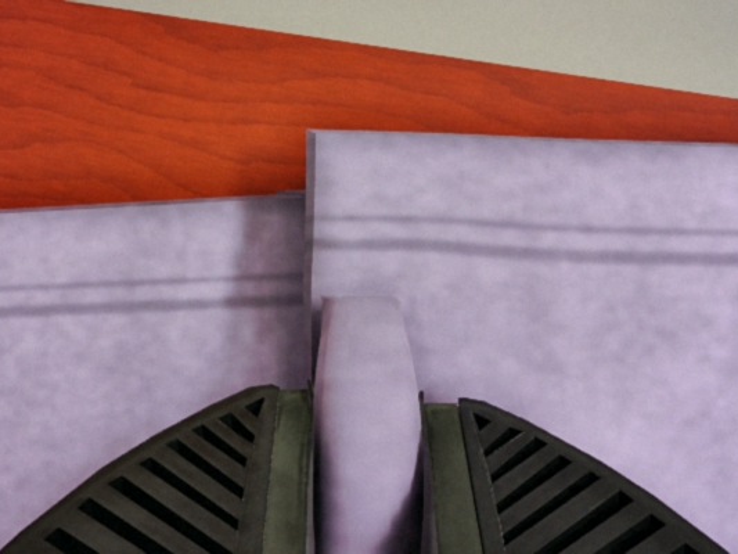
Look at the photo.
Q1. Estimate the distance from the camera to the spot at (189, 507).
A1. 98 mm

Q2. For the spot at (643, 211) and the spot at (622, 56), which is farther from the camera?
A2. the spot at (622, 56)

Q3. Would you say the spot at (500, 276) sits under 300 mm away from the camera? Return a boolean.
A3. true

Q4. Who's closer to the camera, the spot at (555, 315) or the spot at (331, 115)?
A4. the spot at (555, 315)

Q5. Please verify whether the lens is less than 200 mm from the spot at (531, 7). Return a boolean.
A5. false

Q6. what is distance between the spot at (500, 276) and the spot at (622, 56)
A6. 155 mm

